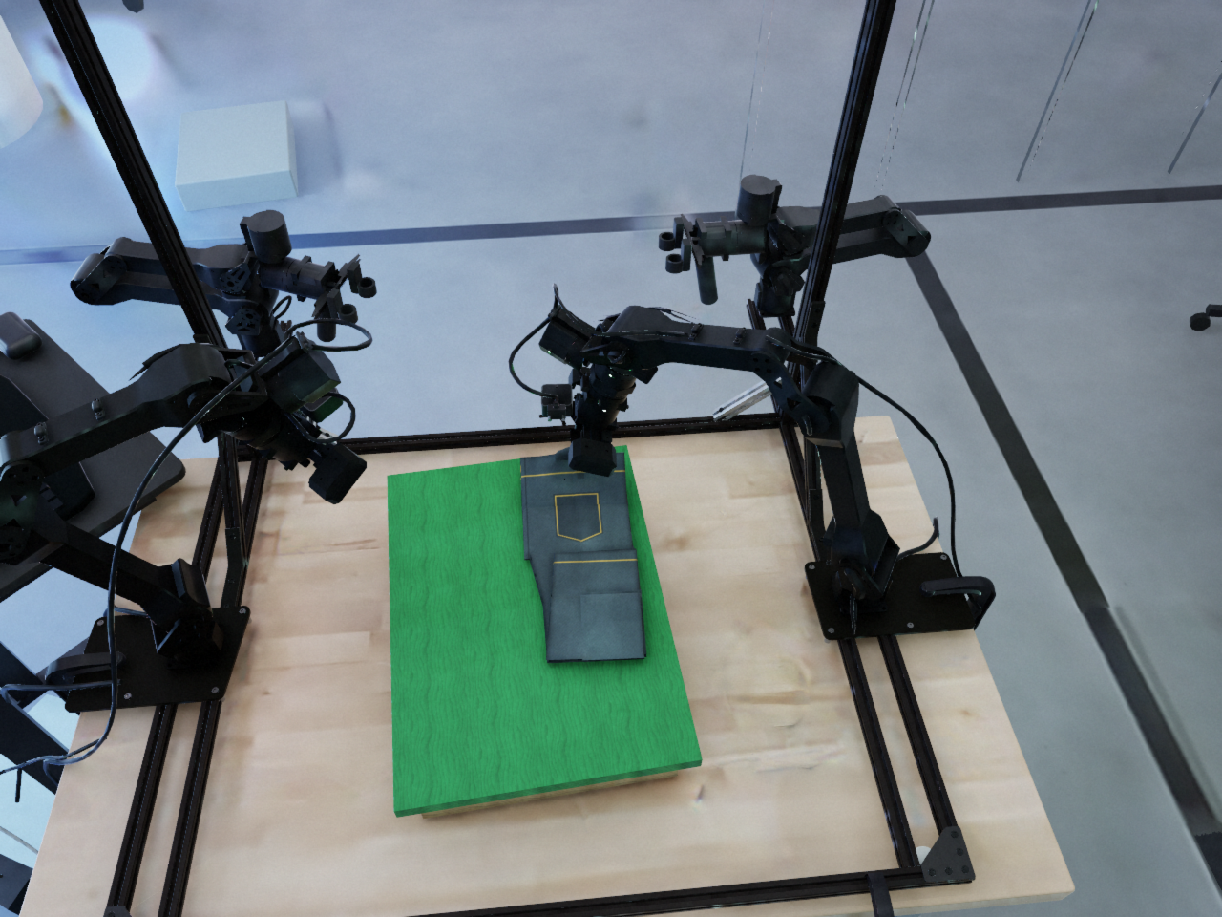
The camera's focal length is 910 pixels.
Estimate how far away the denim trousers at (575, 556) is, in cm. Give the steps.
Physical size ~ 14.6 cm
Opposite edges: (529, 562), (635, 549)
Apparent size = sqrt((635 - 529)**2 + (562 - 549)**2) = 107 px
Distance = focal length * physical size / apparent size = 910 * 14.6 / 107 = 124.2 cm
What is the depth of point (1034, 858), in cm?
109.7
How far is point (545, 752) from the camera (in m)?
1.079
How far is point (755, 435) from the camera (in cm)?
152.5
